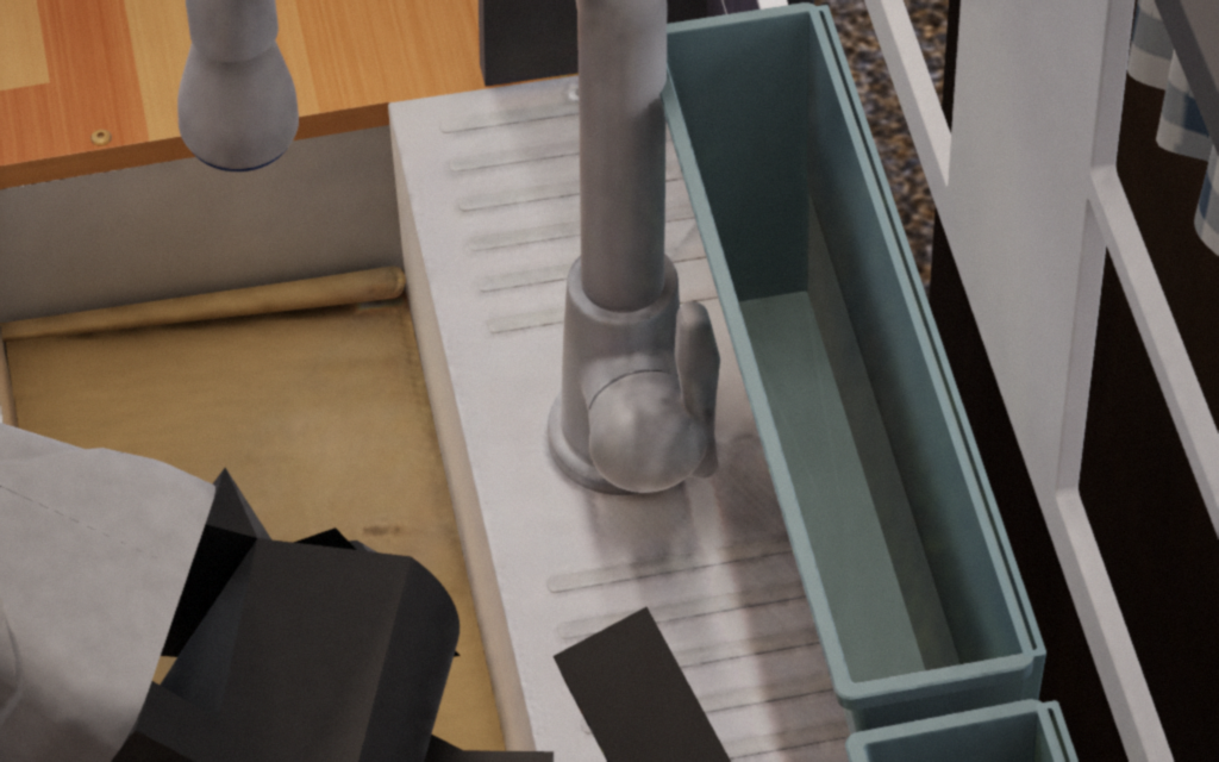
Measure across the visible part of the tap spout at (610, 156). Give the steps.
Actual span ~ 2.5 cm
Edge pixels: (580, 156), (665, 156)
Span in the image = 665 - 580 = 85 px
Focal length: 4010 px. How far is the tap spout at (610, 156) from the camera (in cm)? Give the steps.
Distance from the camera = focal length * actual span / span in the image = 4010 * 2.5 / 85 = 117.9 cm
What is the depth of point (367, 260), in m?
1.453
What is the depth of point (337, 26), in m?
1.417
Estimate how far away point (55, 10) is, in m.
1.424
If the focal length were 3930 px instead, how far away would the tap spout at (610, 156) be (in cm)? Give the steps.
Distance from the camera = focal length * actual span / span in the image = 3930 * 2.5 / 85 = 115.6 cm
